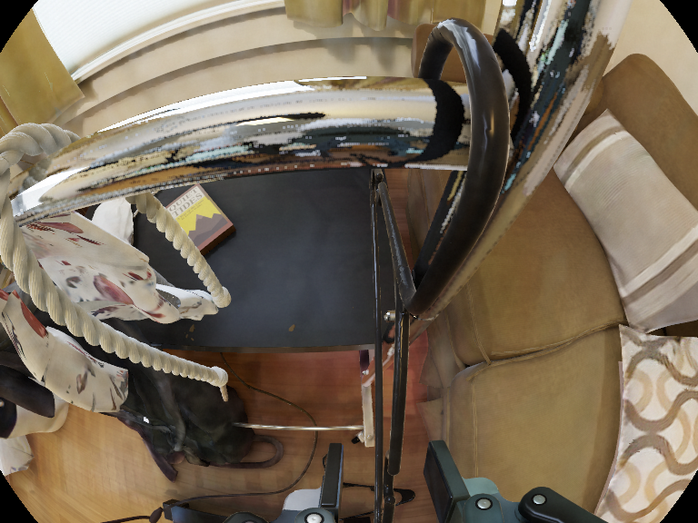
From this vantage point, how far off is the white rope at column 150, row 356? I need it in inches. ~4.9 in.
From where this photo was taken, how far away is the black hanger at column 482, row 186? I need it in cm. ~4.1 cm.
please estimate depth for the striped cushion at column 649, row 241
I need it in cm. ~36.5 cm.
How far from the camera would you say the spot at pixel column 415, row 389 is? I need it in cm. ~79.8 cm.
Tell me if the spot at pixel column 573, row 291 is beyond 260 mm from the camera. Yes.
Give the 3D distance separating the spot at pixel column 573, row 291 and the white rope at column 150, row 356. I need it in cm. ~66.9 cm.
